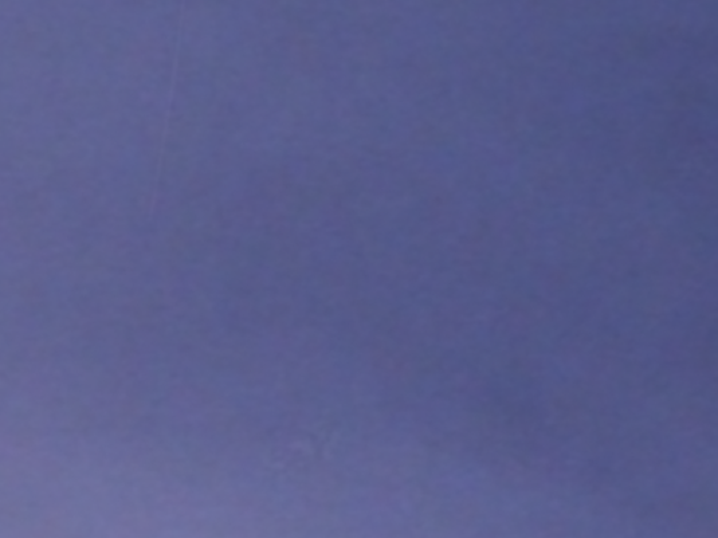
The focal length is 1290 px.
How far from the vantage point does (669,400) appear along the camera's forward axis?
0.584ft

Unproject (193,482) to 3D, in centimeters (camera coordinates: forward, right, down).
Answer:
(17.1, -2.2, 2.9)

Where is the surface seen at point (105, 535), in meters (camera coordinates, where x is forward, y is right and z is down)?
(0.170, -0.034, 0.036)

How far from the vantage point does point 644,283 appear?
7.02 inches

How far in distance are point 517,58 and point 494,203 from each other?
0.064 ft

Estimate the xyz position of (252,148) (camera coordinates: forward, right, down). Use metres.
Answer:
(0.174, -0.014, -0.016)

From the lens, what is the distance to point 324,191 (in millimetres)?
174

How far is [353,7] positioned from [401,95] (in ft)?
0.044

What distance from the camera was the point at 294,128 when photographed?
0.174m

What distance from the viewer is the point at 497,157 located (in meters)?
0.177

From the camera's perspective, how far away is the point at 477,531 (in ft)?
0.573

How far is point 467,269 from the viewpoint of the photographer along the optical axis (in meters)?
0.176

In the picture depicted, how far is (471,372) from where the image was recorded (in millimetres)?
175

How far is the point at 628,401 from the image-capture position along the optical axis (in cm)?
17.7
